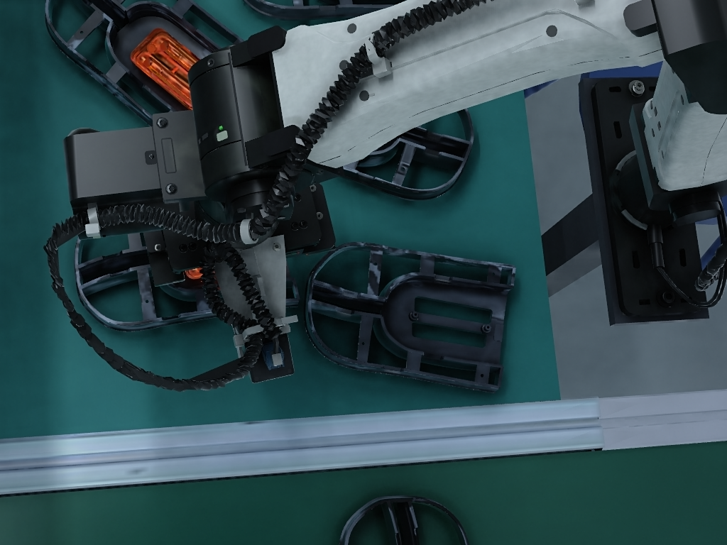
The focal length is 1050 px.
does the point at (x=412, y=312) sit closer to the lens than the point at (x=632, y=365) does yes
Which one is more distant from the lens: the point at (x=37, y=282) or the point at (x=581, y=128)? the point at (x=581, y=128)
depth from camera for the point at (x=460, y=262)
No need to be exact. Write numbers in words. eighty-two centimetres
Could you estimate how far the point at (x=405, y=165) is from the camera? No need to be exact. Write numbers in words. eighty-two centimetres
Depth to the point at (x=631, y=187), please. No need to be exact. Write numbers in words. eighty-two centimetres
